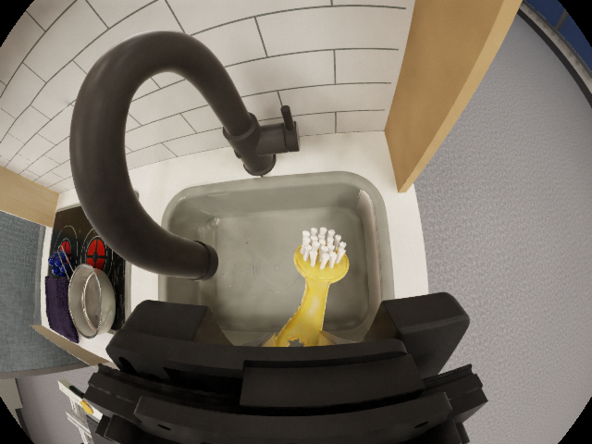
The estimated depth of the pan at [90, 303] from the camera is 23.3 centimeters.
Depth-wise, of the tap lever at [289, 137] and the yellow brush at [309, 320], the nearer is the yellow brush.
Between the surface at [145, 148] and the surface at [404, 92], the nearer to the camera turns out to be the surface at [404, 92].
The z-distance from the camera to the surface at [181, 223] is 26.8 centimeters.
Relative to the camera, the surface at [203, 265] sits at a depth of 13.3 centimeters.
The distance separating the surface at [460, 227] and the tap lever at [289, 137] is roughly 89.8 centimeters.
